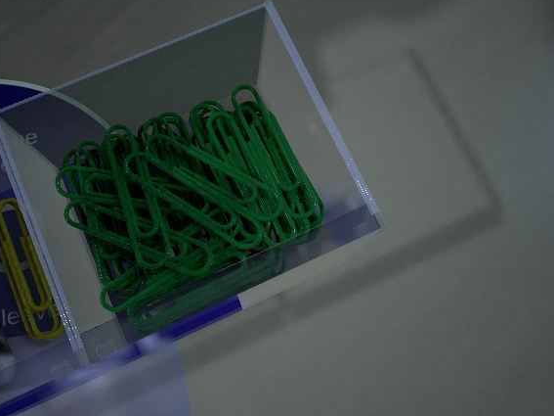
measured distance the surface at (540, 373) to the surface at (352, 312): 7 cm
the green paper clip near (196, 153) depth: 19 cm
point-to-point distance the surface at (191, 405)–the yellow paper clip near (21, 281): 7 cm
the surface at (352, 312) depth value: 20 cm
sensor-to-surface at (154, 265) distance: 18 cm
the surface at (354, 276) depth from viewpoint: 20 cm
the yellow paper clip near (21, 281) range from camera: 19 cm
the surface at (127, 198) observed depth: 18 cm
